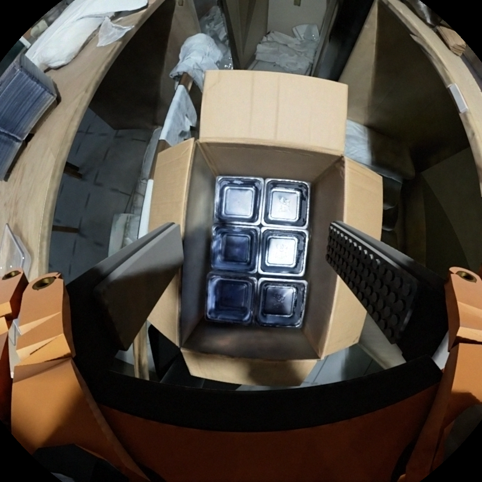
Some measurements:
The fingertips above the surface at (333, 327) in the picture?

yes

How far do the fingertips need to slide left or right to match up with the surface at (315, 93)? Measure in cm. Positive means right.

+10.0

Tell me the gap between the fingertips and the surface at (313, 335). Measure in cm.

31.4

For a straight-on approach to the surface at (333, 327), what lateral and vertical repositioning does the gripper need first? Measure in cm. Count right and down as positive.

(+13.8, +19.2)

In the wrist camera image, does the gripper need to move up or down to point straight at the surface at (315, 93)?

up

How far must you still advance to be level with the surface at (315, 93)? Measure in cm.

19.8

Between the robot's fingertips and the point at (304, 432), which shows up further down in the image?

the point at (304, 432)

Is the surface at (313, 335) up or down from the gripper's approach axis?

down

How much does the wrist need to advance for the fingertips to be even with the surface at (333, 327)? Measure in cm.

12.9

